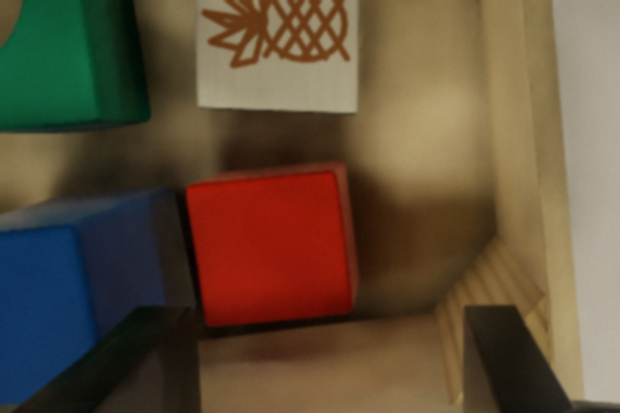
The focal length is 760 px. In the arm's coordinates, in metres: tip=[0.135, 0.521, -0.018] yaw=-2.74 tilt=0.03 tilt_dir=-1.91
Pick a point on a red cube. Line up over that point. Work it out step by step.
Red cube: pixel (272, 258)
Where the gripper would land: (349, 284)
Error right in the image ≈ -0.014 m
Error up in the image ≈ 0.005 m
Image right, in the arm's axes = (cos(yaw), sin(yaw)) = (cos(-2.74), sin(-2.74)) = (-0.920, -0.391)
Image up, in the arm's axes = (-sin(yaw), cos(yaw)) = (0.391, -0.920)
Move = error right · image right + error up · image up = -0.014 · (-0.920, -0.391) + 0.005 · (0.391, -0.920) = (0.015, 0.001) m
New position = tip + move = (0.135, 0.521) + (0.015, 0.001) = (0.150, 0.522) m
Length of the move = √(0.015² + 0.001²) = 0.015 m
Already lined up (within 0.02 m)? 0.015 < 0.02, so yes
